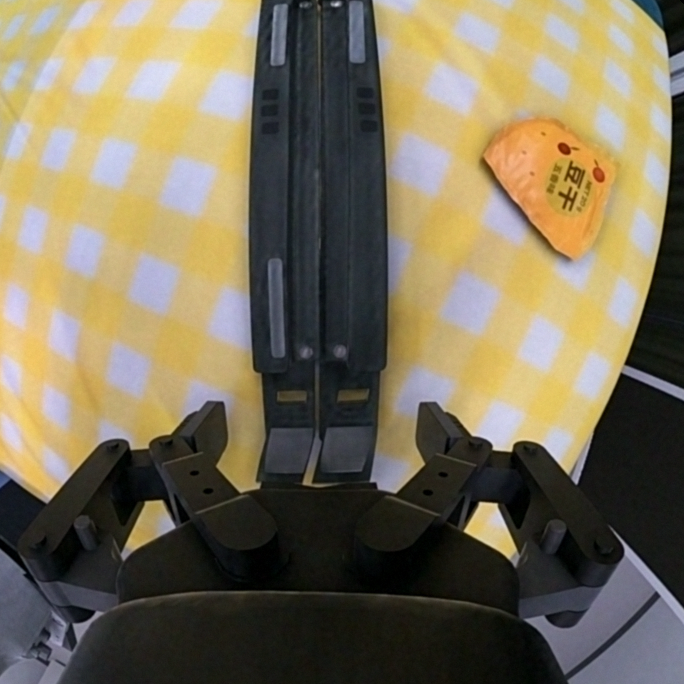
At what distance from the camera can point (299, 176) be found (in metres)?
0.145

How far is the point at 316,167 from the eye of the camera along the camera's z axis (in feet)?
0.474

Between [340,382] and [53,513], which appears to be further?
[340,382]

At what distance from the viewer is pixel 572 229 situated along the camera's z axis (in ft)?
0.511

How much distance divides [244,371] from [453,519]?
5.08 inches

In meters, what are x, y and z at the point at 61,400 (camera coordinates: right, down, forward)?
(-0.190, 0.038, 0.175)

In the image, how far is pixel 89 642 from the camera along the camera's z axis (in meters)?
0.019

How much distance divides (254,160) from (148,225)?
7.0cm

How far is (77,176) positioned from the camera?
0.146 metres

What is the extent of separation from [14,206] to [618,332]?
42.2 centimetres

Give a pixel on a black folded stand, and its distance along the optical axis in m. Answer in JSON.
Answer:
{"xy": [310, 293], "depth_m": 0.157}

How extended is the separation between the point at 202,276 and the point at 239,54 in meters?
0.131

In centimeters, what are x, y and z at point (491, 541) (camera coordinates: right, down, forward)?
(11.5, 15.0, 21.2)

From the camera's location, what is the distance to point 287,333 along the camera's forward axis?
0.511ft

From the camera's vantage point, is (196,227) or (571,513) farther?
(196,227)

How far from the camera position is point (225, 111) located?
0.146 meters

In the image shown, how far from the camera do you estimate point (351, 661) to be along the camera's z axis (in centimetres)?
1.8
